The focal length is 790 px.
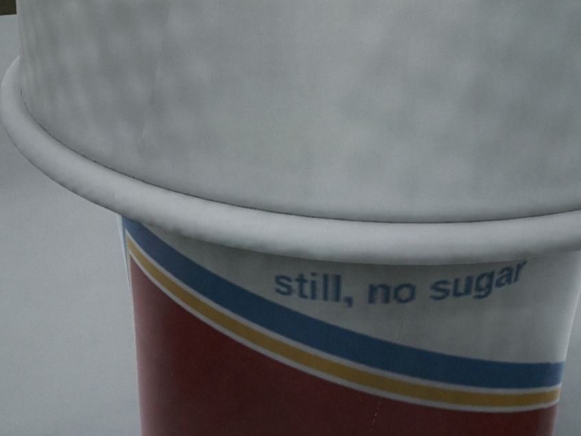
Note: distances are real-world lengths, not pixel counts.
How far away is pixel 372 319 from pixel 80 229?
22.9 cm

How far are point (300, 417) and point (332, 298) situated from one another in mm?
16

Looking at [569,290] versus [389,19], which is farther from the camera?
[569,290]

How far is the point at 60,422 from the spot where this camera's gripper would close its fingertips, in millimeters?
104

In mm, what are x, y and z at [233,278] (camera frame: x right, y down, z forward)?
(-5, 6, 76)

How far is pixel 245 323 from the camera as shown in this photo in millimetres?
78

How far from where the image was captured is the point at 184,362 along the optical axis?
0.087m

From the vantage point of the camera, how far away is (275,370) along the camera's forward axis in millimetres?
80

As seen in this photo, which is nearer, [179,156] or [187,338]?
[179,156]

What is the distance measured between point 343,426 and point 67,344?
166 mm

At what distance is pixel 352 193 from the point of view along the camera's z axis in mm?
54

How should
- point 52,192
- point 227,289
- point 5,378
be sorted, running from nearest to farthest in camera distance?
point 227,289, point 5,378, point 52,192

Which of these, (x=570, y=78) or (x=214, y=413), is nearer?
(x=570, y=78)

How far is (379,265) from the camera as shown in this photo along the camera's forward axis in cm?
7.1

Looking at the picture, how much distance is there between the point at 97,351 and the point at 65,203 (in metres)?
0.094

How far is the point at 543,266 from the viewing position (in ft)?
0.256

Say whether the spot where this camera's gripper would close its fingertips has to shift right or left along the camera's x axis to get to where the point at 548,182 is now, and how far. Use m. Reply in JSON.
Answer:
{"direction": "right", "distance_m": 0.017}

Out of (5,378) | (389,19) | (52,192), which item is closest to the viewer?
(389,19)

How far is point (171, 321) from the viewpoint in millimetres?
86

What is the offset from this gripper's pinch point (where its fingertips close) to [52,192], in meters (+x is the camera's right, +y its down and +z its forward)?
(-0.095, -0.047, 0.192)

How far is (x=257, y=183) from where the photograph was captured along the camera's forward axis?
0.182 ft

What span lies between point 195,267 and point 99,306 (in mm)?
177

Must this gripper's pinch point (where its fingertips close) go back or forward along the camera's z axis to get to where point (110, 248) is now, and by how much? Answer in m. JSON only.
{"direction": "forward", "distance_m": 0.156}

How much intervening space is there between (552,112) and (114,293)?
0.705 ft

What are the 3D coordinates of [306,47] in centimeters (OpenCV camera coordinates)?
(0.1, -1.1, 5.1)

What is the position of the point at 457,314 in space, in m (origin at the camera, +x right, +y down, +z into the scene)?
(0.016, 0.009, 0.075)

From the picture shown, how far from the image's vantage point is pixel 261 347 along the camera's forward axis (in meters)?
0.079
